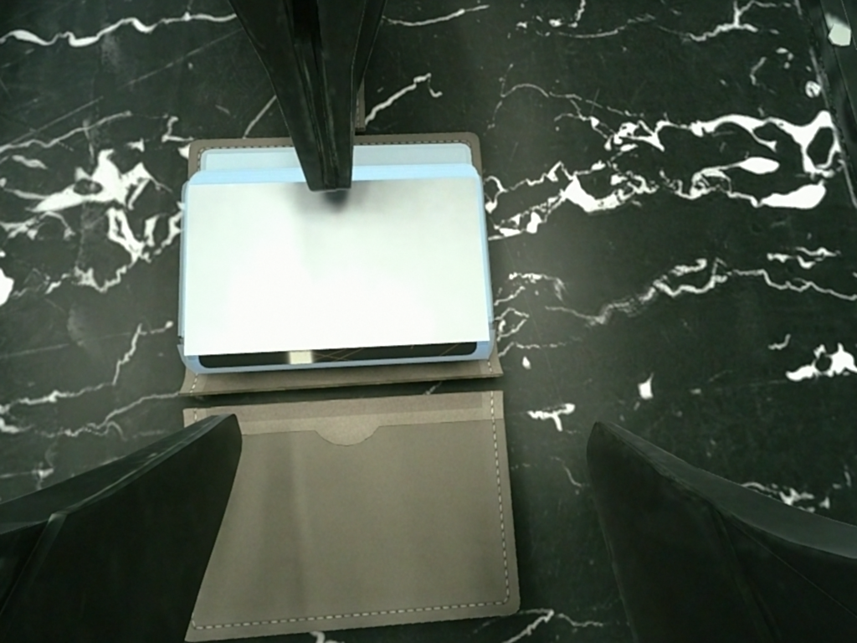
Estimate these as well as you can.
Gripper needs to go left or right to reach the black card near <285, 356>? Left
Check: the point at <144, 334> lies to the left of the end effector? Yes
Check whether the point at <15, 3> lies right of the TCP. No
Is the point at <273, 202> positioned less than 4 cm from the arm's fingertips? No
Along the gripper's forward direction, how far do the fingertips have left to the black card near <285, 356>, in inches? Approximately 1.3 in
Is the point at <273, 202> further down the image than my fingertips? No
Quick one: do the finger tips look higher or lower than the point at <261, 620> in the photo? Higher
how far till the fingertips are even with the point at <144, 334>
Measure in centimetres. Approximately 4.9 cm
